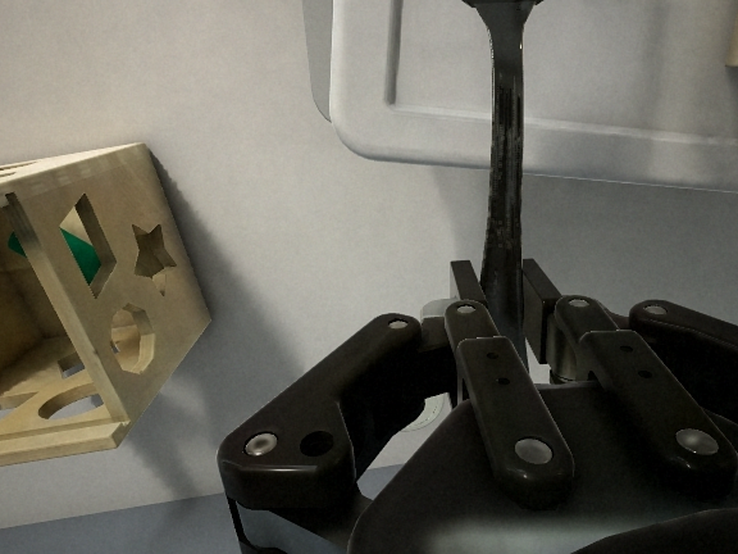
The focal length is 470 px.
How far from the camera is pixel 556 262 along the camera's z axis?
35.9 cm

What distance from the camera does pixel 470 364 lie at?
0.305 feet

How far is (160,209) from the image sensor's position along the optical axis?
13.52 inches

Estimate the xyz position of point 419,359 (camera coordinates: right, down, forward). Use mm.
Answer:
(13, 21, 118)

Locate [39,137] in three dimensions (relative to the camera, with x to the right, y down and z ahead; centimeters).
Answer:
(-22.0, -9.4, 34.2)

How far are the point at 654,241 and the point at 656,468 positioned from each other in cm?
33.6

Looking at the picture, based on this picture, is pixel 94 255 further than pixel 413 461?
Yes

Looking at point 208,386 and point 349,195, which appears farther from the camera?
point 208,386

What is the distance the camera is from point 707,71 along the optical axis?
0.195 meters

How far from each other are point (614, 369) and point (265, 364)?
13.80 inches

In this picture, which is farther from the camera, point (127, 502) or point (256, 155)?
point (127, 502)

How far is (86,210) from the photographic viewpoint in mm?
275

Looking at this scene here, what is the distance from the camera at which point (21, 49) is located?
1.051 ft

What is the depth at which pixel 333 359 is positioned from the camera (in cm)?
10.7

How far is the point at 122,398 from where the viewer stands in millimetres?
272

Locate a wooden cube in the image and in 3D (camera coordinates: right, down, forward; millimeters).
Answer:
[12, 304], at (-261, 20, 376)

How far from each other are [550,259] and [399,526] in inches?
12.78
